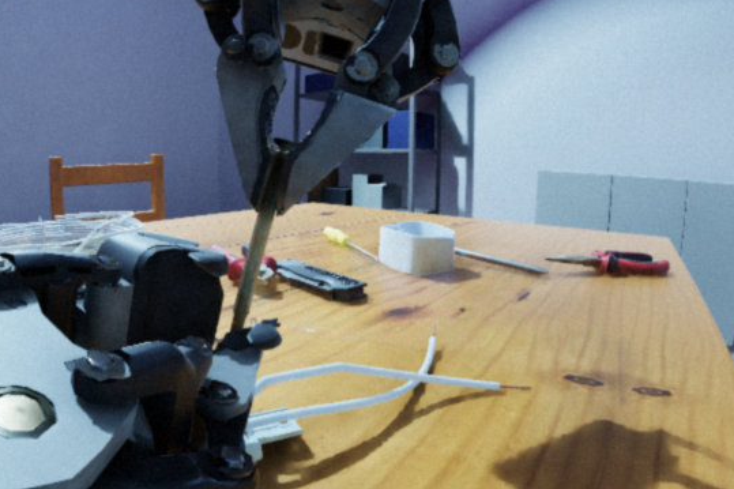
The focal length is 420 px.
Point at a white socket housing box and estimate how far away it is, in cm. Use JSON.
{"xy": [411, 240], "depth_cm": 43.2}
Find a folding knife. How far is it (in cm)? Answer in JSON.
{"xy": [292, 273], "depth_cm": 41.0}
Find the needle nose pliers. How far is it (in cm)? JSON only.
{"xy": [616, 262], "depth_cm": 41.8}
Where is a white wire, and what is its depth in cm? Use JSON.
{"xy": [390, 397], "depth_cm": 18.6}
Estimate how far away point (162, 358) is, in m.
0.064
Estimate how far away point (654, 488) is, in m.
0.111
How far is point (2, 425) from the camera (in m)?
0.036
